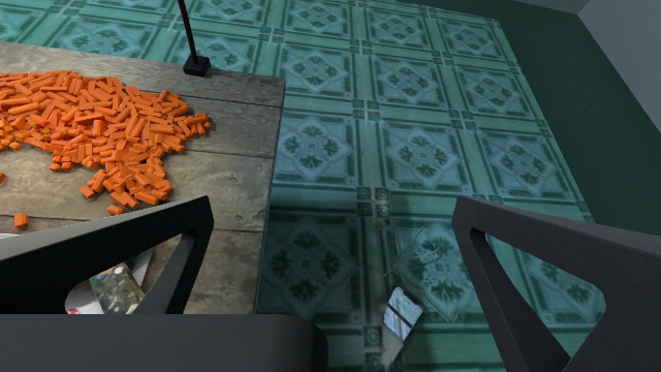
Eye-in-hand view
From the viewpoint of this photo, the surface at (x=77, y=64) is 39.8 cm away.
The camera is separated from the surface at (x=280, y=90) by 43.3 cm.
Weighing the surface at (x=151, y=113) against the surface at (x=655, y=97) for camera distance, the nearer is the surface at (x=151, y=113).
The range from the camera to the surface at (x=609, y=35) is 135.1 cm.
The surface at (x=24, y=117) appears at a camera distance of 32.7 cm.
